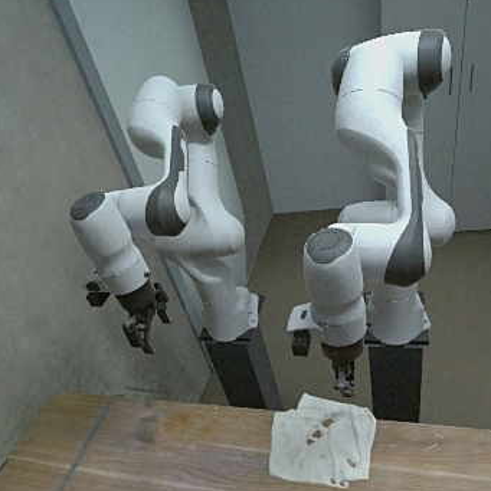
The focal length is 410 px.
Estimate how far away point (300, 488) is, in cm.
87.4
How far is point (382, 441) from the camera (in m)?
0.914
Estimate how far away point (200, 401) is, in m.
2.223
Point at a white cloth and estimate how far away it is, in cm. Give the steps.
Pixel: (291, 428)
Edge pixels: (270, 432), (371, 448)
Size in the image = sqrt((371 - 270)^2 + (448 - 432)^2) = 102 px
True size ≈ 23.1 cm
Distance from the camera = focal length * true size / size in the image = 410 * 23.1 / 102 = 92.9 cm
